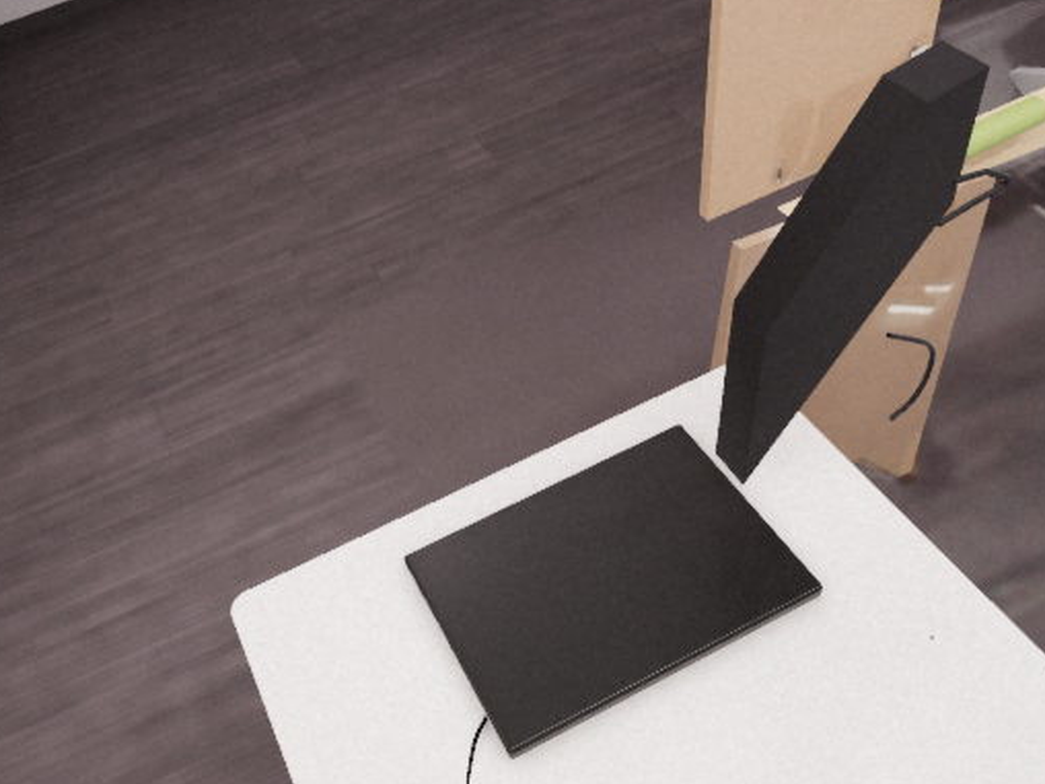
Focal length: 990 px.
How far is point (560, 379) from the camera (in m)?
2.309
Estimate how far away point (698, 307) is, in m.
2.378
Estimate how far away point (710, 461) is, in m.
1.177
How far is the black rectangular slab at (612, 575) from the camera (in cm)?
112.7
